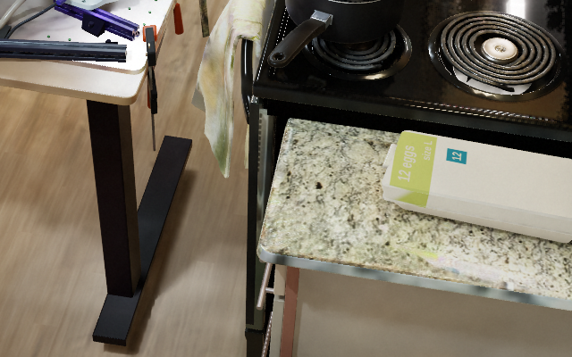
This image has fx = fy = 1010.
Question: ok so the stove burner coil at x=491, y=49 and the white container at x=507, y=188, which one is further away from the camera in this shot
Answer: stove burner coil

Question: Out of the surface at x=65, y=319 and the surface at x=306, y=314, which is closer in?
Answer: surface at x=306, y=314

Question: Please verify whether the lens is less than 0.93 m from the black pot at x=314, y=17. (yes/no)
Answer: no

Question: Tell me the depth offset from the surface at x=148, y=103 to the surface at x=206, y=192. [meters] No need to be exact. Number only.
Answer: 0.7

Question: Could you work out the distance between the black pot at x=314, y=17 and the white container at x=507, y=188? [meters] No need to be exact. Number only.
Answer: 0.4

Question: In the actual world, the surface at x=65, y=319 is how far from the stove burner coil at x=491, y=49? [meters] No need to be exact. Number only.
Answer: 1.2

